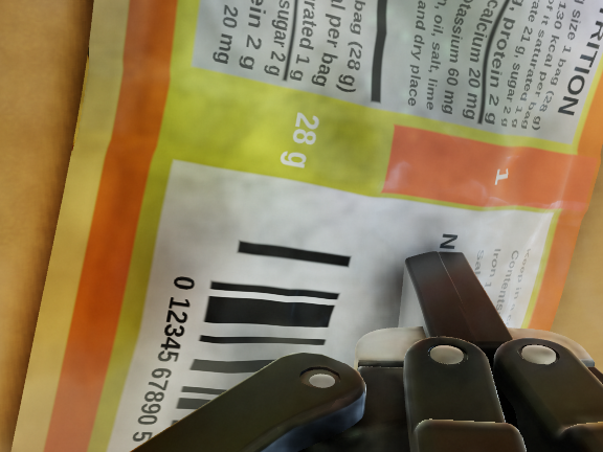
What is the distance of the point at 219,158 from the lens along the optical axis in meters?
0.139

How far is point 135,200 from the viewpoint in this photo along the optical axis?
0.452 feet

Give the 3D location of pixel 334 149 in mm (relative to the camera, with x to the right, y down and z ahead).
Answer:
(6, -13, 148)

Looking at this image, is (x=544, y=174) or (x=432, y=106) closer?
(x=432, y=106)

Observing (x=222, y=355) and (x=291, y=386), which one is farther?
(x=222, y=355)

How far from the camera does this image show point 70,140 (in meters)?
0.136

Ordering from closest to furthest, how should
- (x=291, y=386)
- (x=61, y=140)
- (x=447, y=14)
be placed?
(x=291, y=386) → (x=61, y=140) → (x=447, y=14)

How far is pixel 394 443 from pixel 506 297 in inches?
3.00

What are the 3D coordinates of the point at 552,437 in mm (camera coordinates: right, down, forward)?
(30, 26, 108)

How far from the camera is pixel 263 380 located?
0.116 meters

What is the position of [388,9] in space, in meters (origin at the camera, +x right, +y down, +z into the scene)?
(0.015, -0.036, 0.148)

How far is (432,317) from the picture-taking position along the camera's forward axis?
0.460ft

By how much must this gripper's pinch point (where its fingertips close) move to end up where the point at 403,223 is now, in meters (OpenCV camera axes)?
(-0.005, -0.014, -0.011)

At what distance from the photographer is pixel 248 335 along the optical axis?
0.150 meters

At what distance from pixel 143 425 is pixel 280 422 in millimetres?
49

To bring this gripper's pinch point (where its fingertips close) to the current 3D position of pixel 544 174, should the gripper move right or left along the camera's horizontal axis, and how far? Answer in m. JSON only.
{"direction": "right", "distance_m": 0.027}

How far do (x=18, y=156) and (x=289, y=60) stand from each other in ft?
0.146

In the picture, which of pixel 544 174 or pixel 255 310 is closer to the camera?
pixel 255 310

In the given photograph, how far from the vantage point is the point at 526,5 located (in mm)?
162

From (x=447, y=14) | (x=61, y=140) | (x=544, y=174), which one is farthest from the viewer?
(x=544, y=174)

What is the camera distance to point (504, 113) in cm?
16.8

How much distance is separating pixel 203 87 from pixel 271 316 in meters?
0.041

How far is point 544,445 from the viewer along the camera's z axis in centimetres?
10.9

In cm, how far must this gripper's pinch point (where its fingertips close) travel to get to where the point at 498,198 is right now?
2.4

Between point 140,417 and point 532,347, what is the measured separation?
0.065 meters

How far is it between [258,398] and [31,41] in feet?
0.202
